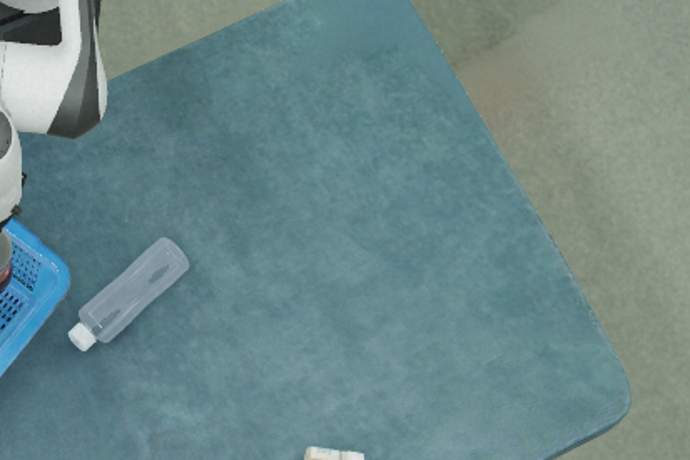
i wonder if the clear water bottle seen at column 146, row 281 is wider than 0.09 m no
